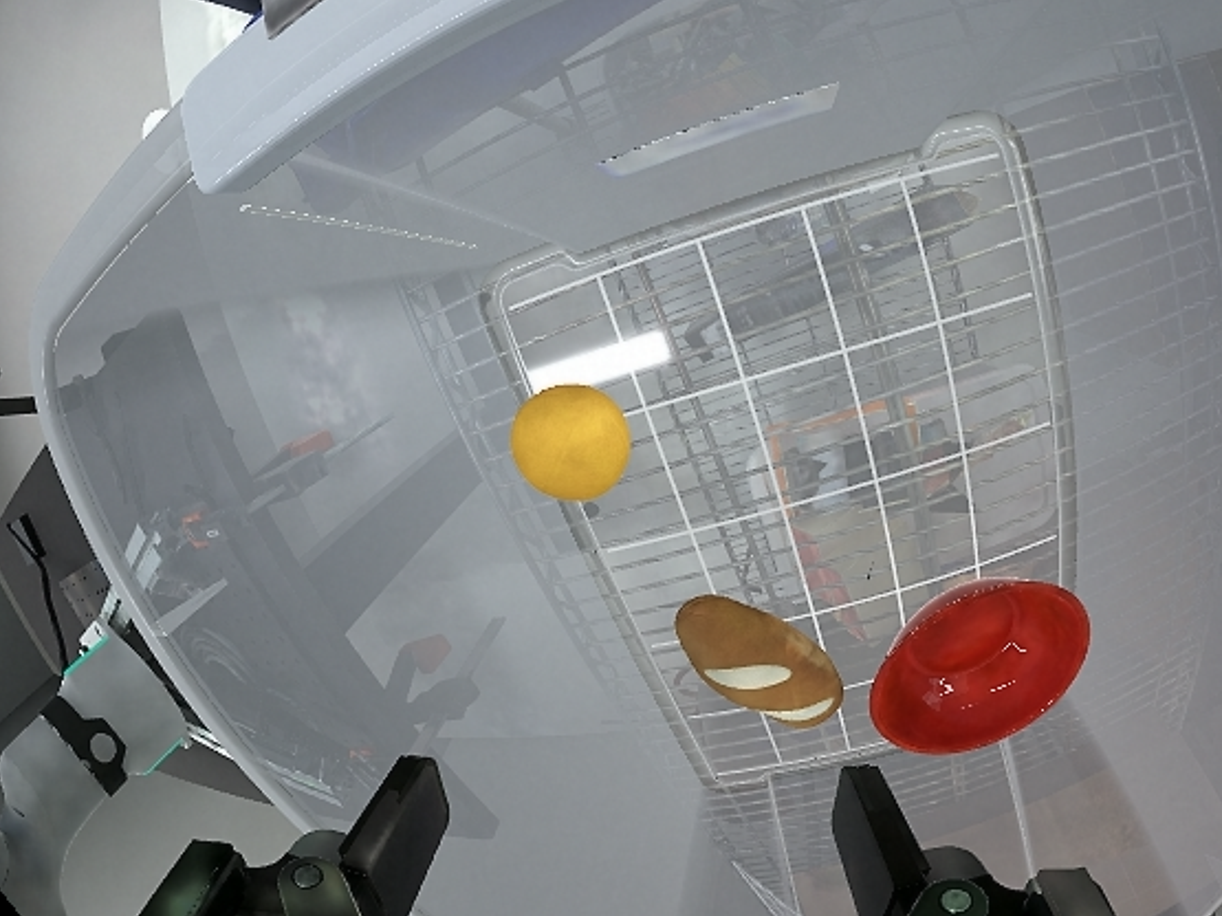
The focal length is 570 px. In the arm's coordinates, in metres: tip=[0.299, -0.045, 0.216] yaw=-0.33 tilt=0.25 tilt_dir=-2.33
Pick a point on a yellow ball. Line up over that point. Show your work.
Yellow ball: at (566, 419)
Going straight down, the gripper lands at: (700, 428)
Error right in the image ~ -0.063 m
Error up in the image ~ 0.021 m
Image right, in the arm's axes = (cos(yaw), sin(yaw)) = (cos(-0.33), sin(-0.33)) = (0.946, -0.324)
Image up, in the arm's axes = (-sin(yaw), cos(yaw)) = (0.324, 0.946)
Move = error right * image right + error up * image up = -0.063 * (0.946, -0.324) + 0.021 * (0.324, 0.946) = (-0.053, 0.040) m
New position = tip + move = (0.299, -0.045) + (-0.053, 0.040) = (0.246, -0.005) m
Length of the move = sqrt((-0.053)**2 + 0.040**2) = 0.066 m
Already lined up (within 0.02 m)? 0.066 >= 0.02, so no
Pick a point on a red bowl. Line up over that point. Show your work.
Red bowl: at (998, 659)
Going straight down, the gripper lands at: (700, 428)
Error right in the image ~ 0.234 m
Error up in the image ~ -0.179 m
Image right, in the arm's axes = (cos(yaw), sin(yaw)) = (cos(-0.33), sin(-0.33)) = (0.946, -0.324)
Image up, in the arm's axes = (-sin(yaw), cos(yaw)) = (0.324, 0.946)
Move = error right * image right + error up * image up = 0.234 * (0.946, -0.324) + (-0.179) * (0.324, 0.946) = (0.163, -0.245) m
New position = tip + move = (0.299, -0.045) + (0.163, -0.245) = (0.462, -0.290) m
Length of the move = sqrt(0.163**2 + (-0.245)**2) = 0.294 m
Already lined up (within 0.02 m)? 0.294 >= 0.02, so no
